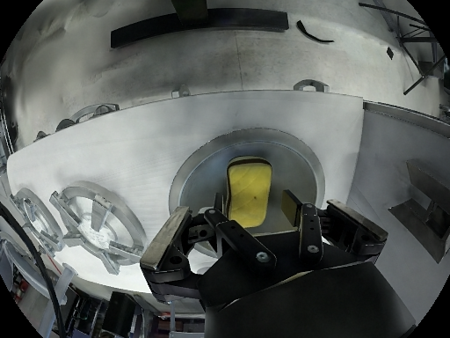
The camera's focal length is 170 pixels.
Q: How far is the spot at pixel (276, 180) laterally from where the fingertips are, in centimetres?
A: 3.9 cm right
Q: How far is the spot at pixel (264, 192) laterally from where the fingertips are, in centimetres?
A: 1.4 cm right
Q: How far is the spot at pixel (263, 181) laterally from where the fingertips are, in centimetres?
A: 1.2 cm right
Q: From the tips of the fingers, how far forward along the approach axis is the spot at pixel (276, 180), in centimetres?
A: Approximately 4.5 cm
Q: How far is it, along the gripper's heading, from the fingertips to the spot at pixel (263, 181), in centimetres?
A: Approximately 0.7 cm
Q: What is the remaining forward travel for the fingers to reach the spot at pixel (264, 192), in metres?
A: Approximately 0.007 m
